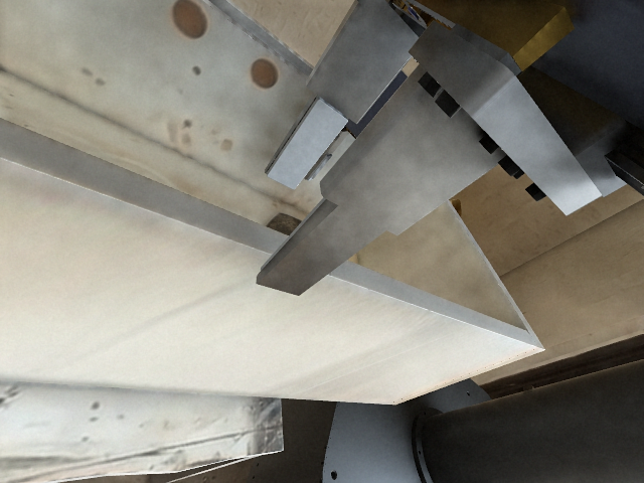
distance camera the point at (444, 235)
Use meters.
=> 0.435 meters
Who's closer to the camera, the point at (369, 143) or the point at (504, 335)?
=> the point at (369, 143)
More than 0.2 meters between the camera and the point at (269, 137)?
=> yep
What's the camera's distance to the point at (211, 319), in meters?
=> 0.173 meters
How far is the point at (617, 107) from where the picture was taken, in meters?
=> 0.042 meters
